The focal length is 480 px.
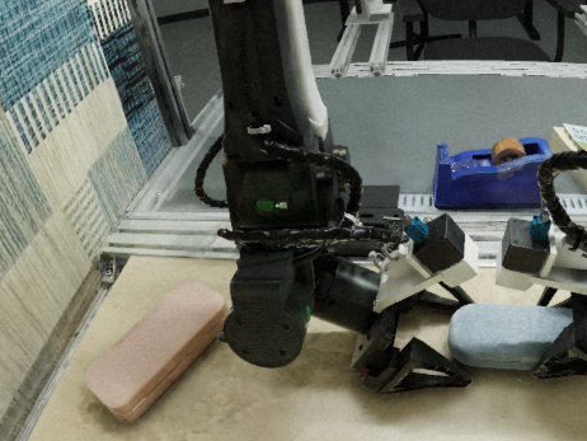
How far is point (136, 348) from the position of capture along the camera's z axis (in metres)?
0.45

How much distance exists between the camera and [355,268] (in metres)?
0.41

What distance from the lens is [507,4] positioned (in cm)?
164.4

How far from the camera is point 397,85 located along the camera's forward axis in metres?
0.87

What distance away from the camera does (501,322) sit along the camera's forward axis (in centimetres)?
39.2

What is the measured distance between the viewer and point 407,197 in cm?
60.8

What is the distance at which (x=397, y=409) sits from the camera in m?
0.39

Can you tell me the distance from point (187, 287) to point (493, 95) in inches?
24.48

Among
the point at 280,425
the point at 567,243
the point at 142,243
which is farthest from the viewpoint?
the point at 142,243

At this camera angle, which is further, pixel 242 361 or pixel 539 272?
pixel 242 361

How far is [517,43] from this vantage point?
65.93 inches

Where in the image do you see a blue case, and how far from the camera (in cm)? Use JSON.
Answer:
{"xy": [506, 347], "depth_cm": 37.4}

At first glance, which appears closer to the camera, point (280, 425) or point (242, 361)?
point (280, 425)

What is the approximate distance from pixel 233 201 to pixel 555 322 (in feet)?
0.98

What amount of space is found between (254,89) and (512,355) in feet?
0.98

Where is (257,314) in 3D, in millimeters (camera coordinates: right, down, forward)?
(-25, 64, 325)

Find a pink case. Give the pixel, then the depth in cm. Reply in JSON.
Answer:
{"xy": [151, 369], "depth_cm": 42.9}

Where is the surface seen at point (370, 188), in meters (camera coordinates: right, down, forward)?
(0.101, -0.042, 0.628)

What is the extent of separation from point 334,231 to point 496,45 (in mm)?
1722
